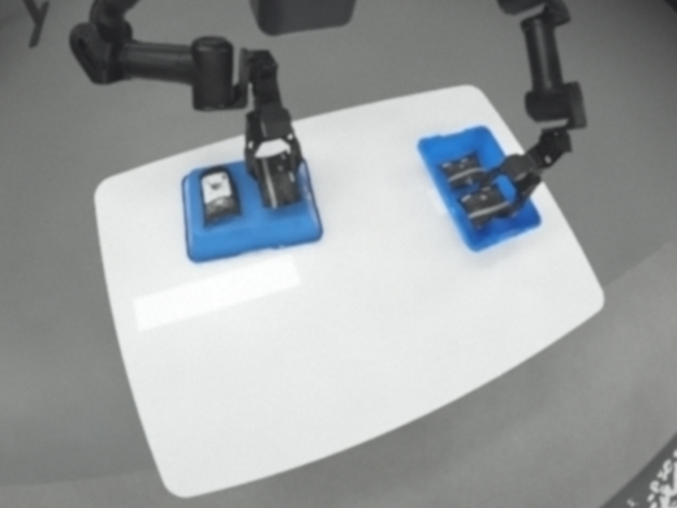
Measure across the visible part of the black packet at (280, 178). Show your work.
Physical size: about 7.8 cm
Edges: (258, 184), (293, 175)
Size in the image = sqrt((293 - 258)^2 + (184 - 175)^2) = 36 px
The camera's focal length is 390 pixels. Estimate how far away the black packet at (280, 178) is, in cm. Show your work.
Distance from the camera = focal length * physical size / size in the image = 390 * 7.8 / 36 = 84.5 cm
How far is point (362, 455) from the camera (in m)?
1.33
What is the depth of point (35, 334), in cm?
138.9
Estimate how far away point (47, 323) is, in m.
1.42
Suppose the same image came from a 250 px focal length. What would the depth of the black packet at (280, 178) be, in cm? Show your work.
Distance from the camera = focal length * physical size / size in the image = 250 * 7.8 / 36 = 54.2 cm
